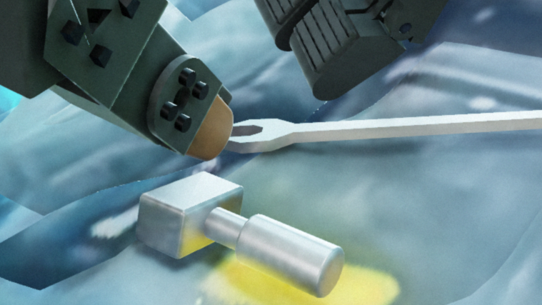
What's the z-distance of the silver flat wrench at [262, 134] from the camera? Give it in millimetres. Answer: 242 mm.
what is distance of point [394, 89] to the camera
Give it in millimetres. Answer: 279 mm.
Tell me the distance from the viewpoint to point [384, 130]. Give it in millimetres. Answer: 239 mm.
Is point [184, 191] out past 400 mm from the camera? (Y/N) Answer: N.
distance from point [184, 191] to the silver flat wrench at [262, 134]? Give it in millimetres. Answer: 62 mm.
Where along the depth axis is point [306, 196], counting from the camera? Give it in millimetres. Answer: 223 mm.
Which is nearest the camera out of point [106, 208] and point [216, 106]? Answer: Point [216, 106].
